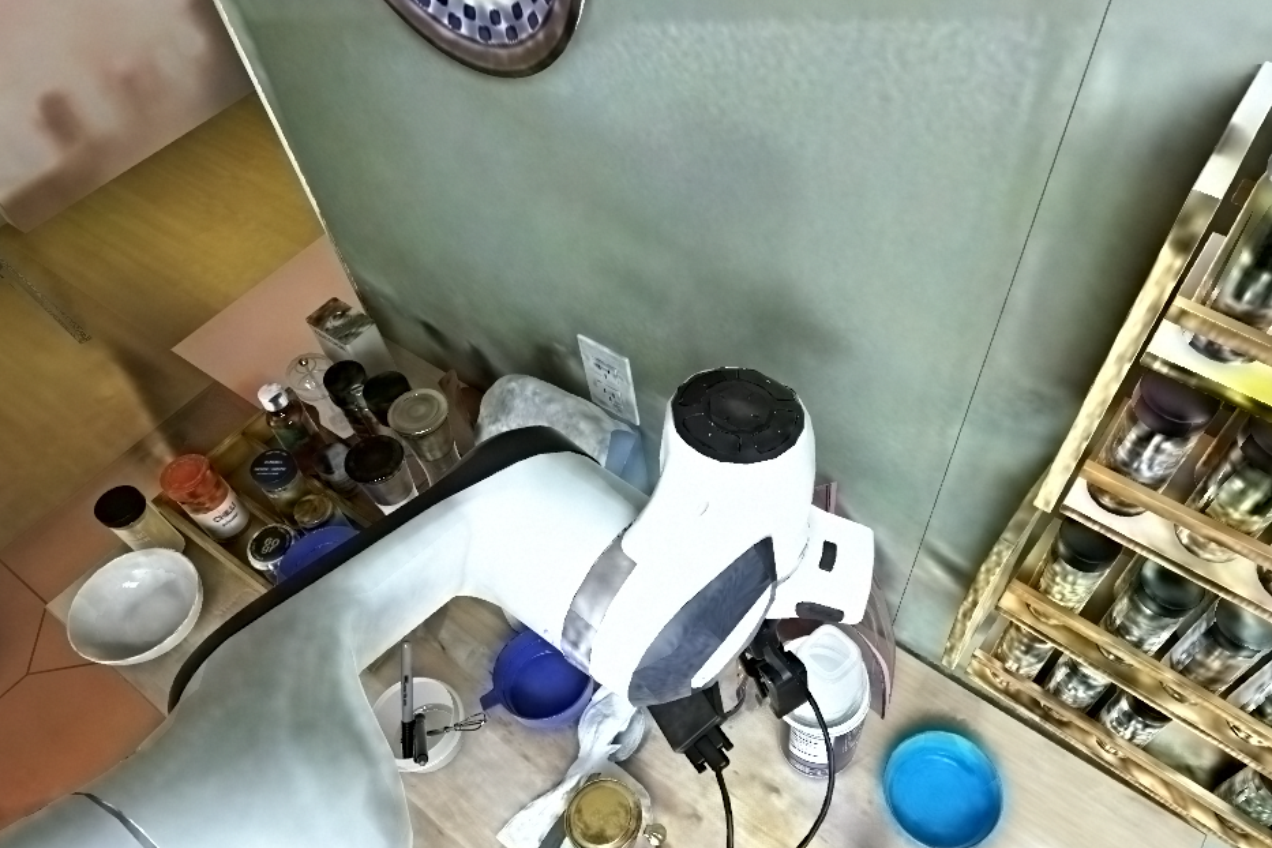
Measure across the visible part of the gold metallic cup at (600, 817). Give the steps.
Real span: about 7.3 cm
Endpoints: (567, 807), (639, 829)
Apparent span = sqrt((639 - 567)^2 + (829 - 807)^2) = 75 px
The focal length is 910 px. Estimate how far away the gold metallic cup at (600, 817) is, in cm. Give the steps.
Distance from the camera = focal length * real span / apparent span = 910 * 7.3 / 75 = 88.6 cm
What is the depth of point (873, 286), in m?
0.660
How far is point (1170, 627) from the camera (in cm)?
59.3
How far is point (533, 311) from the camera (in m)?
0.993
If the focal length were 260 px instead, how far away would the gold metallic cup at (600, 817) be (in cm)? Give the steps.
Distance from the camera = focal length * real span / apparent span = 260 * 7.3 / 75 = 25.3 cm
